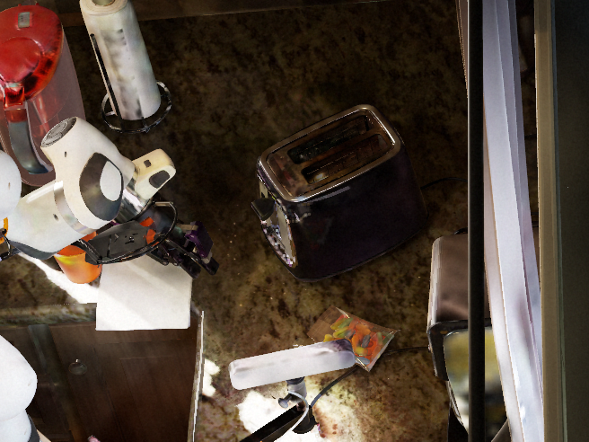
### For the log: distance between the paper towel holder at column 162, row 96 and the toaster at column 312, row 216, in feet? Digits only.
1.7

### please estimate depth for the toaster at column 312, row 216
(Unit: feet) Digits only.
14.4

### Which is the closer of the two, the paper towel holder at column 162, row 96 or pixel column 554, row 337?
pixel column 554, row 337

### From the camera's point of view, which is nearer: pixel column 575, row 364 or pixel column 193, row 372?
pixel column 575, row 364

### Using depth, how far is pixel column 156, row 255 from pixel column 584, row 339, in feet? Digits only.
5.5

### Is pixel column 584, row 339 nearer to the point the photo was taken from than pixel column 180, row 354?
yes

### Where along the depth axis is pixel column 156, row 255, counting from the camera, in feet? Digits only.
14.5

